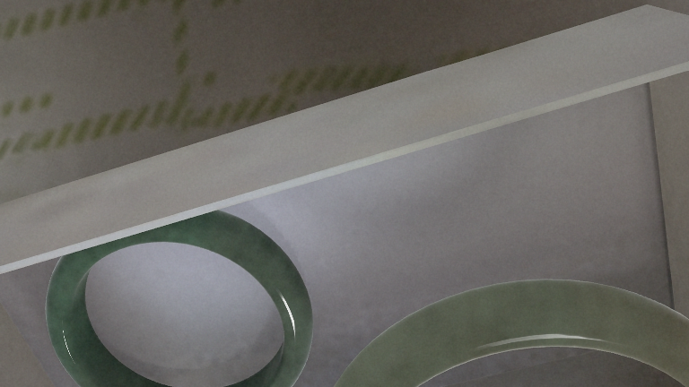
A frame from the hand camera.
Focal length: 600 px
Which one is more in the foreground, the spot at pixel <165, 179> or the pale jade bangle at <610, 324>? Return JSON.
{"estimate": "pale jade bangle at <610, 324>"}
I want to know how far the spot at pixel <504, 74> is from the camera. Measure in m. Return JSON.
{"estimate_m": 0.125}
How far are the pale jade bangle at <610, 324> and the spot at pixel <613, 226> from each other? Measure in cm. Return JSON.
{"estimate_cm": 8.8}
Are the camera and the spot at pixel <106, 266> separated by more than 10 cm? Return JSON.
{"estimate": true}
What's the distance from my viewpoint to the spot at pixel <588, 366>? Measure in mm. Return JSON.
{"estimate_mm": 174}
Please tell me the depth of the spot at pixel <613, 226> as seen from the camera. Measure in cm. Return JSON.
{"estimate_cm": 16.2}
